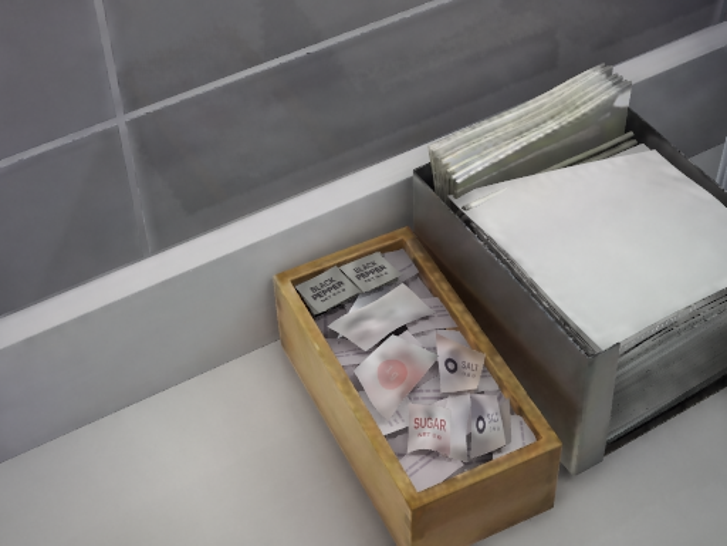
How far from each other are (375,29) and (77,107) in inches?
6.58

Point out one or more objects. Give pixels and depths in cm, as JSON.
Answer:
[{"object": "napkin", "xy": [643, 255], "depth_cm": 70.6}, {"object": "salt packet", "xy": [465, 367], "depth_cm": 71.2}, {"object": "sugar packet", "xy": [422, 423], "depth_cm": 68.6}, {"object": "white packet", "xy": [398, 300], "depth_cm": 74.5}, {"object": "pepper packet", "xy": [379, 270], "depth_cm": 76.1}]

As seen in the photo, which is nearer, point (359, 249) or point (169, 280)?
point (169, 280)

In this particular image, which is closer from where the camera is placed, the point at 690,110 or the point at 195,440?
the point at 195,440

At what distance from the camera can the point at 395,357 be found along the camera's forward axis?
0.718 m

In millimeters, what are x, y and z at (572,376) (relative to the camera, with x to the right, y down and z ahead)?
(109, 54, 678)

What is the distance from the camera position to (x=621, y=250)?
70.8 cm

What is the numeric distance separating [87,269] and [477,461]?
9.23 inches

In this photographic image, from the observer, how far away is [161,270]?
2.361 ft

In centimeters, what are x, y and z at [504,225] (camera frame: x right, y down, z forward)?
(7.9, -2.7, 72.6)

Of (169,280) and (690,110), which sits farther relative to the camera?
(690,110)

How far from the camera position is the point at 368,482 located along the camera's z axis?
2.364 feet

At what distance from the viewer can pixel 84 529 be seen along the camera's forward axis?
28.45 inches

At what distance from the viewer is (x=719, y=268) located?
70.1 cm

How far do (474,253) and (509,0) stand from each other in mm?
145

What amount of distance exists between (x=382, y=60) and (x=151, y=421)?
252 millimetres

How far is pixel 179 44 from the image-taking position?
63.5 centimetres

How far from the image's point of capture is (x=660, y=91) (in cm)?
83.7
